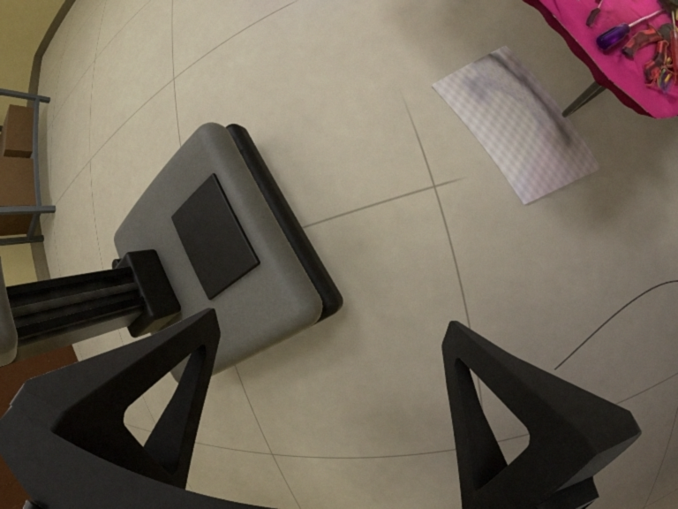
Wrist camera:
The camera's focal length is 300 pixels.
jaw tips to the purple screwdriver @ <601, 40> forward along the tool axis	21.6 centimetres
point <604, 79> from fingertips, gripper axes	33.1 centimetres right, then 16.3 centimetres up, then 22.4 centimetres forward
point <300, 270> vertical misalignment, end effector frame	20.0 centimetres down
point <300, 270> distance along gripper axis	37.2 centimetres
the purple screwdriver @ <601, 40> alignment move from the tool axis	31.7 centimetres right, then 21.2 centimetres up
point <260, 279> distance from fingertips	42.3 centimetres
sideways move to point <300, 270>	7.1 centimetres left
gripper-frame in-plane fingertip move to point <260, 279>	13.9 centimetres left, then 20.3 centimetres down
